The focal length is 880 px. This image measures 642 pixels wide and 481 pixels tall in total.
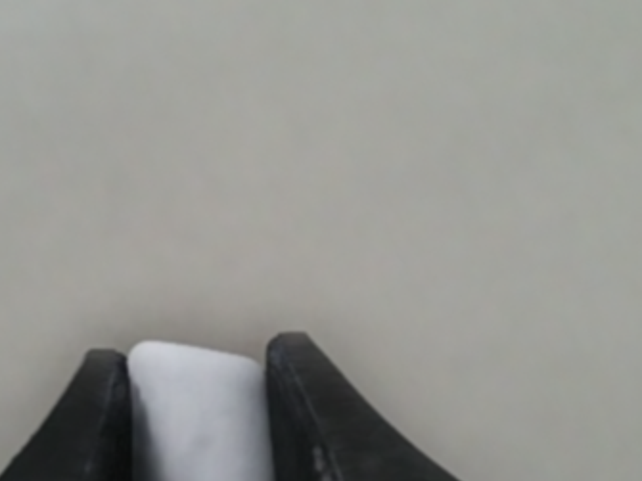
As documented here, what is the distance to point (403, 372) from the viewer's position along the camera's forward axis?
0.134m

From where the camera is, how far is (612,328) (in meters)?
0.140

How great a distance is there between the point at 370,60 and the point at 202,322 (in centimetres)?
4.8

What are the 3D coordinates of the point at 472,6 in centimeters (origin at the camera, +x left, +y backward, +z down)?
(-2.3, -14.5, -3.6)

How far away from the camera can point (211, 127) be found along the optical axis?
136mm

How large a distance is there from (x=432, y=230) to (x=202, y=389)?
49mm

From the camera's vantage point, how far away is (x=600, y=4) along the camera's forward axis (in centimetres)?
14.9

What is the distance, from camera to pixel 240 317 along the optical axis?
0.132 metres

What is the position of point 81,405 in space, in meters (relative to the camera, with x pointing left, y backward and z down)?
(0.027, -0.097, 0.019)

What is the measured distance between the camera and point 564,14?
14.7 cm

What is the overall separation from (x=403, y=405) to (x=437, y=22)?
0.060m

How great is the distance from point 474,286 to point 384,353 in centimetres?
1.7

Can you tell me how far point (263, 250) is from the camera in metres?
0.134

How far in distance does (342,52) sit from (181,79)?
0.083 feet

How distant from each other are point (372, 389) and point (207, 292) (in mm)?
29

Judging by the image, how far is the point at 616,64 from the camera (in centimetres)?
14.7

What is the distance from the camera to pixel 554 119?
0.474 ft

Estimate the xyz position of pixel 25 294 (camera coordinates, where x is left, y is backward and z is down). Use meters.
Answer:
(0.044, -0.128, 0.008)
